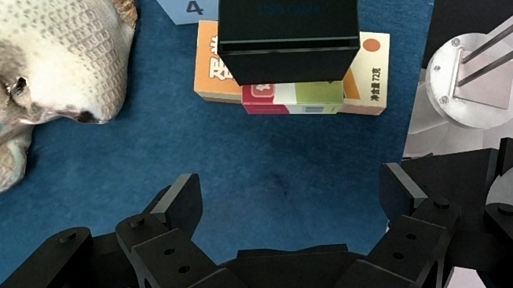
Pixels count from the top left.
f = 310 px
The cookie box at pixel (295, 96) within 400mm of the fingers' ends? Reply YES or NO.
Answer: YES
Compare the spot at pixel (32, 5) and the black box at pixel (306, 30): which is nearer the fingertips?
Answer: The black box at pixel (306, 30) is nearest.
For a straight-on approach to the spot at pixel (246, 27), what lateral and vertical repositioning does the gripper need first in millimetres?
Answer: 30mm left and 77mm up should do it.
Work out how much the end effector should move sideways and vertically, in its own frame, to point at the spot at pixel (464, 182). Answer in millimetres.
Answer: Move 250mm right and 125mm down.
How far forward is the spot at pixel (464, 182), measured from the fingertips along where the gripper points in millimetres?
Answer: 252mm.
